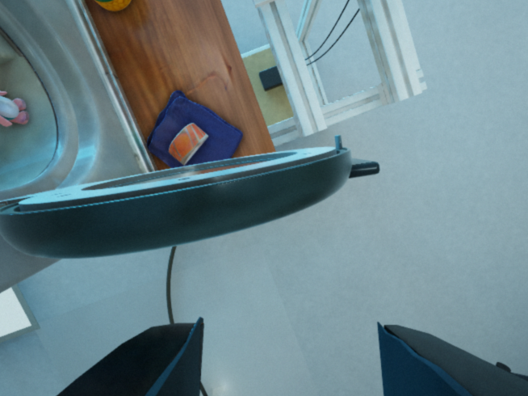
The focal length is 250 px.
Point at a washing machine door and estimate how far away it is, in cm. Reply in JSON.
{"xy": [223, 209], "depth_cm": 10.3}
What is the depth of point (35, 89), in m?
0.321
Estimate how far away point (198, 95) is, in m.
0.423
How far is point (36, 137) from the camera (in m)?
0.317
